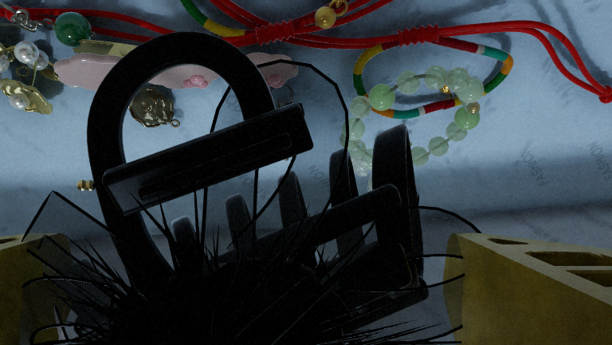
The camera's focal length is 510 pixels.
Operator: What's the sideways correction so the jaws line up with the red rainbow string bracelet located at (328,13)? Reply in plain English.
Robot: The left-right offset of the red rainbow string bracelet located at (328,13) with respect to the end effector is 0.6 in to the right.
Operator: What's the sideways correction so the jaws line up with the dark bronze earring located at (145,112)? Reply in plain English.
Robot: The left-right offset of the dark bronze earring located at (145,112) with respect to the end effector is 1.7 in to the left.
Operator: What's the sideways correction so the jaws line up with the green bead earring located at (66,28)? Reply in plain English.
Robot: The left-right offset of the green bead earring located at (66,28) with respect to the end effector is 2.3 in to the left.
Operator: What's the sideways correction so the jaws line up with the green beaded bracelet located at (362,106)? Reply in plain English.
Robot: The left-right offset of the green beaded bracelet located at (362,106) with respect to the end effector is 1.1 in to the right.
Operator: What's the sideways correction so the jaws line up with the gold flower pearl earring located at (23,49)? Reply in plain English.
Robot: The left-right offset of the gold flower pearl earring located at (23,49) with respect to the end effector is 2.8 in to the left.
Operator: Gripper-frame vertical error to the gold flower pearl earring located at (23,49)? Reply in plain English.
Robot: To bring the jaws onto the gold flower pearl earring located at (23,49) vertically in the wrist view, the gripper should travel 1.2 in up.
